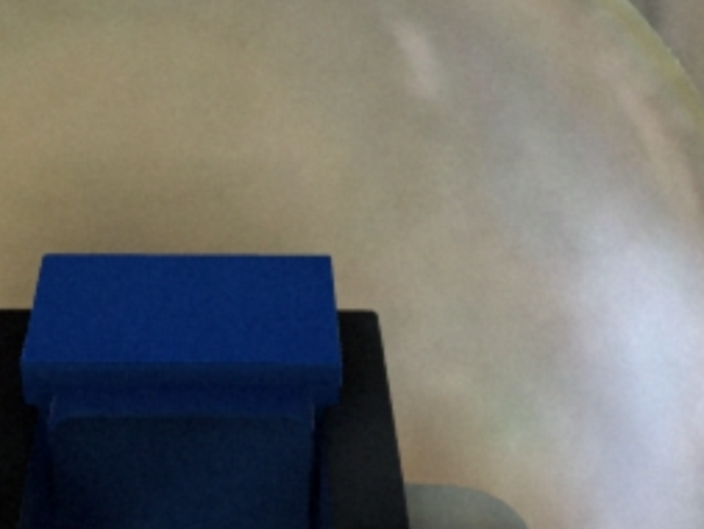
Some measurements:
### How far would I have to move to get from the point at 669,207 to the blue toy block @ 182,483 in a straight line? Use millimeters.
56 mm

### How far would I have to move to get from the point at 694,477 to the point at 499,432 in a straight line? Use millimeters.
32 mm

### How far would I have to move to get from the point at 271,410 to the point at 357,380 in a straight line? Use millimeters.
13 mm

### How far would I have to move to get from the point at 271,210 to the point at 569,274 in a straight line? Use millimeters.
39 mm

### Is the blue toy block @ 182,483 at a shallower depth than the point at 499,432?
Yes

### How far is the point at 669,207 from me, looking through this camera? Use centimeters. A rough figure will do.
15 cm

